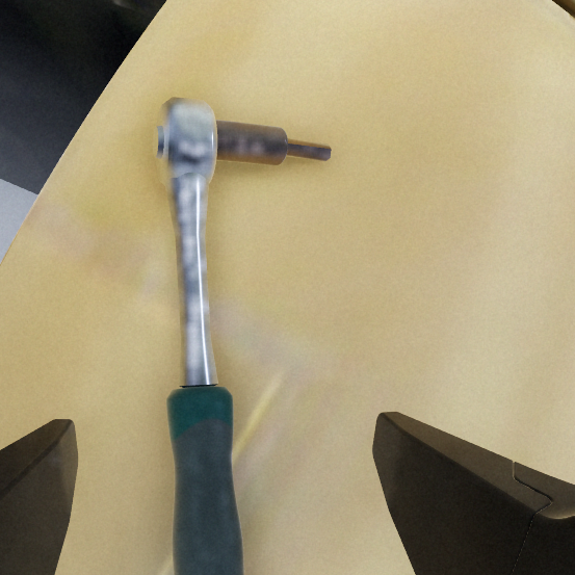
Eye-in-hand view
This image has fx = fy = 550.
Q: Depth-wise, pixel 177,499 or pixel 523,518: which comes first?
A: Pixel 523,518.
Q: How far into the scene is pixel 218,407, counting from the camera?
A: About 129 millimeters.
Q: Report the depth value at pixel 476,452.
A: About 86 millimeters.
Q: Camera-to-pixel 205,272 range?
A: About 141 millimeters.
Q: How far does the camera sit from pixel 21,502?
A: About 69 millimeters.
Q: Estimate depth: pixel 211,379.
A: About 134 millimeters.
